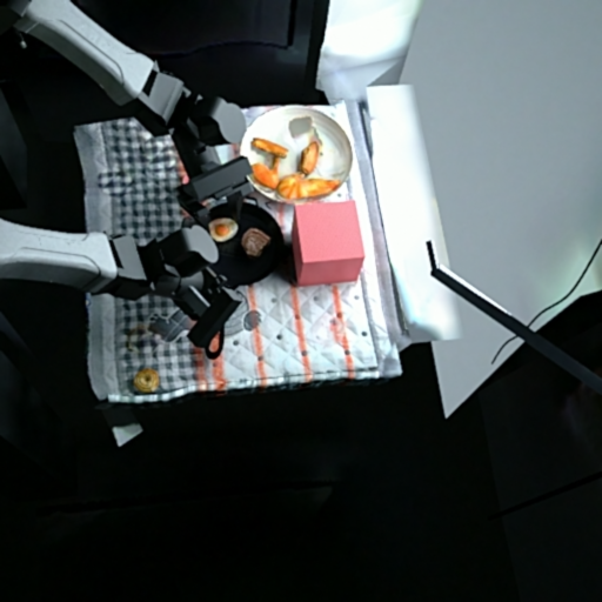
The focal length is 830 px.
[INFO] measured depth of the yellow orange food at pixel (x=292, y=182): 1.4 m
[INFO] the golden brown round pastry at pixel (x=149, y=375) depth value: 1.3 m
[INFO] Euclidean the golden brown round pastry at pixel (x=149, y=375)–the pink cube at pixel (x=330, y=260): 0.3 m
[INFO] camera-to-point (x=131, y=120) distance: 1.4 m
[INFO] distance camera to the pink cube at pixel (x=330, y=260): 1.3 m
